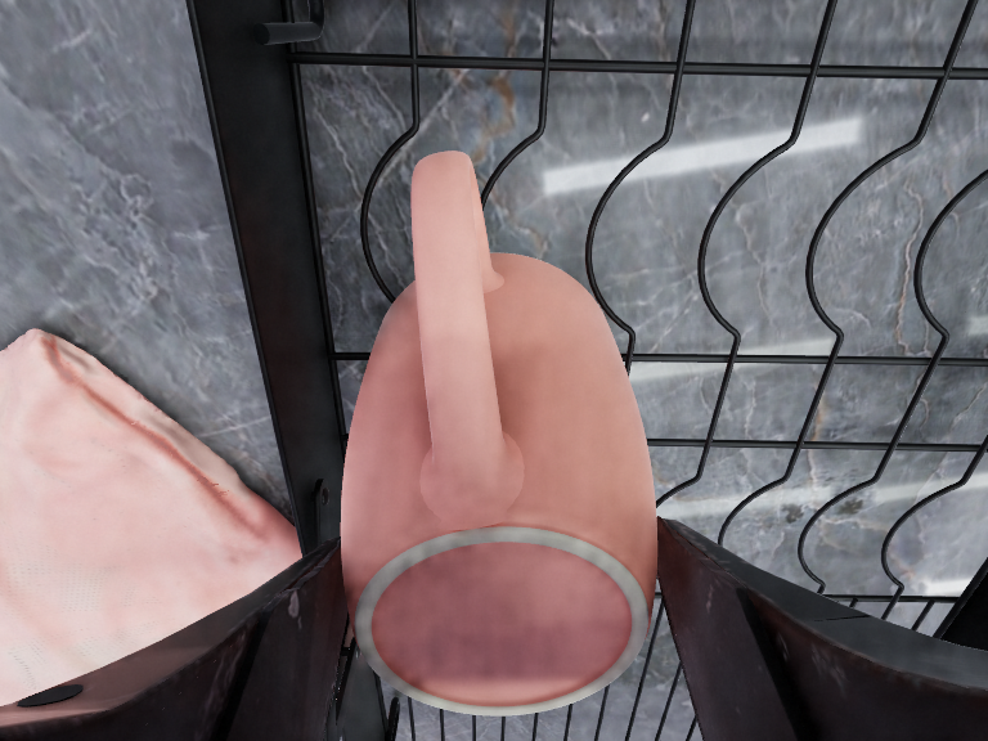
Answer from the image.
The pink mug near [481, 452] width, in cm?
6.8 centimeters
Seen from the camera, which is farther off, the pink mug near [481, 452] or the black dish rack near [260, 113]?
The black dish rack
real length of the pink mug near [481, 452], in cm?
11.8 centimeters
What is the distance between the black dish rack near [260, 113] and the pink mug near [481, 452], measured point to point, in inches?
3.9 inches
